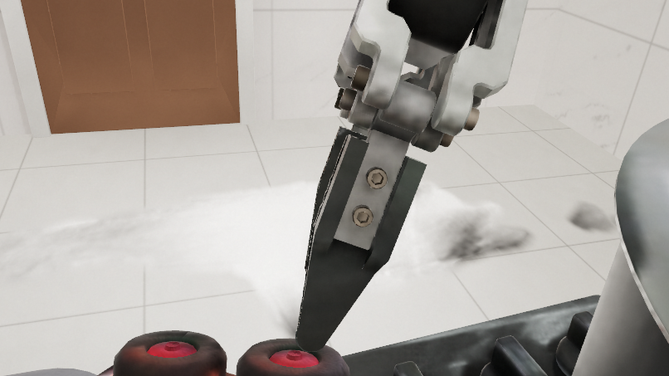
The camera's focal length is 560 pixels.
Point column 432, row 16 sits 14.4 centimetres from the camera.
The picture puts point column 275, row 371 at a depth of 18.1 centimetres.
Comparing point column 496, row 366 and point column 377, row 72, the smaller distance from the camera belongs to point column 377, row 72.
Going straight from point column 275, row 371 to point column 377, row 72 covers 10.9 centimetres.
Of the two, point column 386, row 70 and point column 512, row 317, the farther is point column 512, row 317.
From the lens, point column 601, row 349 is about 11.1 centimetres away.
